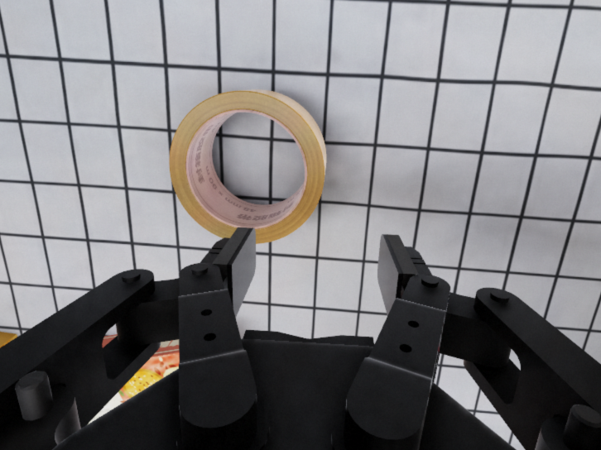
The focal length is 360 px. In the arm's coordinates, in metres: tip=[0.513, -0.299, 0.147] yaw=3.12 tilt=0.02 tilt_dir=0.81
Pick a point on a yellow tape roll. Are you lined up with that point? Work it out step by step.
Yellow tape roll: at (194, 180)
Where the gripper would land: (325, 179)
Error right in the picture ≈ -0.085 m
Error up in the picture ≈ 0.006 m
Picture right, in the arm's axes = (cos(yaw), sin(yaw)) = (cos(3.12), sin(3.12)) = (-1.000, 0.022)
Picture up, in the arm's axes = (-sin(yaw), cos(yaw)) = (-0.022, -1.000)
Move = error right * picture right + error up * picture up = -0.085 * (-1.000, 0.022) + 0.006 * (-0.022, -1.000) = (0.085, -0.008) m
New position = tip + move = (0.513, -0.299) + (0.085, -0.008) = (0.598, -0.307) m
Length of the move = sqrt(0.085^2 + (-0.008)^2) = 0.085 m
Lined up (within 0.02 m)? 0.085 >= 0.02, so no
